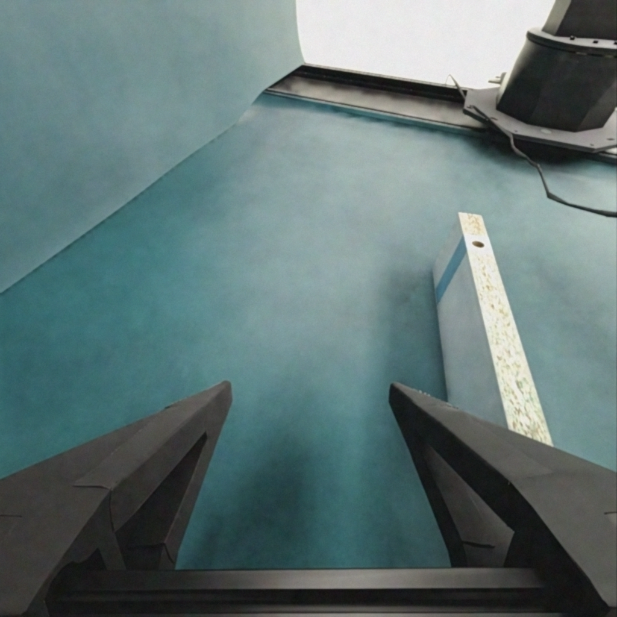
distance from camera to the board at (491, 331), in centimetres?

The camera sees the board at (491, 331) at a depth of 15.7 cm.

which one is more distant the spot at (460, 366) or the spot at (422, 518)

Measured from the camera, the farther of the spot at (460, 366) and the spot at (422, 518) is the spot at (460, 366).

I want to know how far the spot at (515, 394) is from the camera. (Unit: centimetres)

The estimated depth of the spot at (515, 394) from the camera is 13.6 cm.

